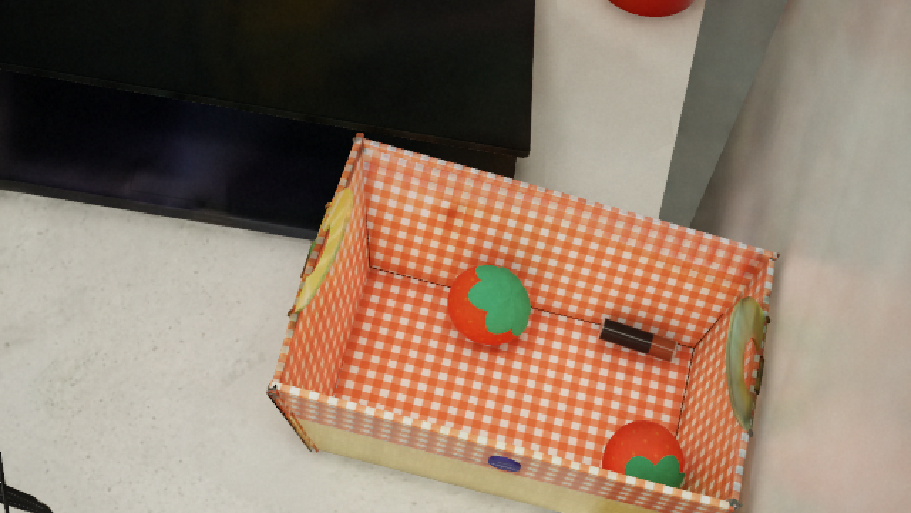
Check whether the strawberry located at (496, 304) measures more than 3 centimetres from side to side.
A: Yes B: No
Answer:
A
Checking: how far is the strawberry located at (496, 304) from my camera right now?
A: 171.7 centimetres B: 101.3 centimetres
Answer:
B
what's the real distance the battery located at (636, 342) to the strawberry located at (496, 304)
A: 7.2 centimetres B: 10.1 centimetres
Answer:
B
